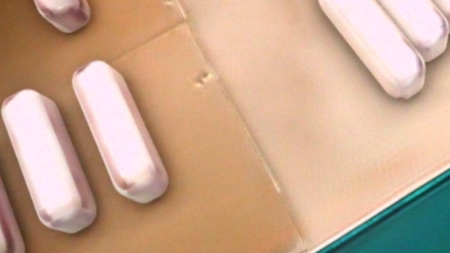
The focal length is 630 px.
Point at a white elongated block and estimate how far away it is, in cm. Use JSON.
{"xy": [48, 133], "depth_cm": 44.2}
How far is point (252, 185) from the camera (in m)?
0.444
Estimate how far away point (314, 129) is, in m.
0.455
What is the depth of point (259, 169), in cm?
44.7
